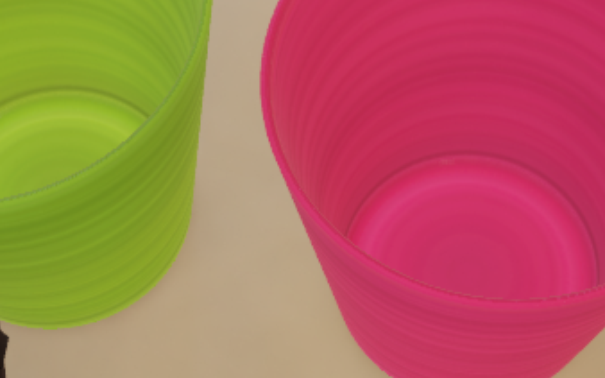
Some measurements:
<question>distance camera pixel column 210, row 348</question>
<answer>0.302 m.</answer>
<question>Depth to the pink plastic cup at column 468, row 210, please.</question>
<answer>0.311 m.</answer>
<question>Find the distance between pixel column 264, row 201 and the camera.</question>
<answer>0.316 m.</answer>
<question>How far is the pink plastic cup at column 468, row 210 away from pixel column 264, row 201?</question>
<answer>0.042 m.</answer>
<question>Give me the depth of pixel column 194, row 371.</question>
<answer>0.300 m.</answer>
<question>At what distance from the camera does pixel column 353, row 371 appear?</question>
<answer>0.299 m.</answer>
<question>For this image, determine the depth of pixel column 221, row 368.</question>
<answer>0.300 m.</answer>
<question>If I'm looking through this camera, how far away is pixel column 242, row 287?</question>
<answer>0.308 m.</answer>
